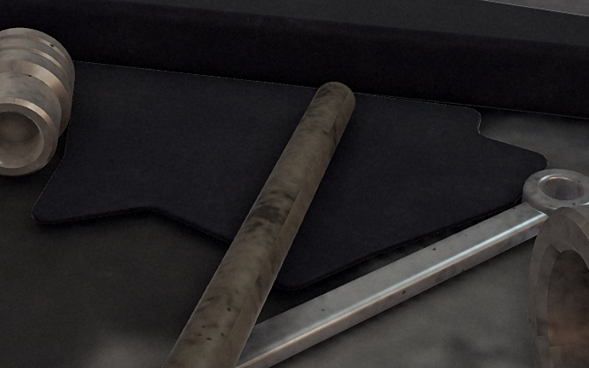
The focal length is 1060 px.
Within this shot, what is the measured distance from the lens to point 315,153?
0.165m

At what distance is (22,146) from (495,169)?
0.080 metres

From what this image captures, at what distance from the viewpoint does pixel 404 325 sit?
0.484ft

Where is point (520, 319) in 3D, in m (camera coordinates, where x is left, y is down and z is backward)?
(-0.032, 0.019, -0.148)

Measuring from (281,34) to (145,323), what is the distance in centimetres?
7.1

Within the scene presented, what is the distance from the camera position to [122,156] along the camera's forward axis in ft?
0.597

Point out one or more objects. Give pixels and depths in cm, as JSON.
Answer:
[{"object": "black tapered strip", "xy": [493, 48], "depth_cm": 19.0}, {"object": "small metal socket", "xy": [4, 83], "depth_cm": 17.5}, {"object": "long rusty rod", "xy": [251, 259], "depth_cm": 13.7}]

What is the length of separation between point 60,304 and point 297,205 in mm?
36

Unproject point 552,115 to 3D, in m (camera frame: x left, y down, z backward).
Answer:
(-0.048, -0.013, -0.197)

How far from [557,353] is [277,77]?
9.1 centimetres

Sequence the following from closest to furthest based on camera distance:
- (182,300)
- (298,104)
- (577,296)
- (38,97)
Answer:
(577,296)
(182,300)
(38,97)
(298,104)

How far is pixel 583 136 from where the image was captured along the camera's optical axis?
0.190 m

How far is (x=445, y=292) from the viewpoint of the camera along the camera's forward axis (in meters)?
0.154

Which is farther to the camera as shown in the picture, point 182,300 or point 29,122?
point 29,122

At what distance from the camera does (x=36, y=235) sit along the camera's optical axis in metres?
0.167

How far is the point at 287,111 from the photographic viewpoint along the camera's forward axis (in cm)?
19.4

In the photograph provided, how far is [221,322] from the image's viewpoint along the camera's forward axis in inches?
4.90

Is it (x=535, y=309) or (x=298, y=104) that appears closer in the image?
(x=535, y=309)
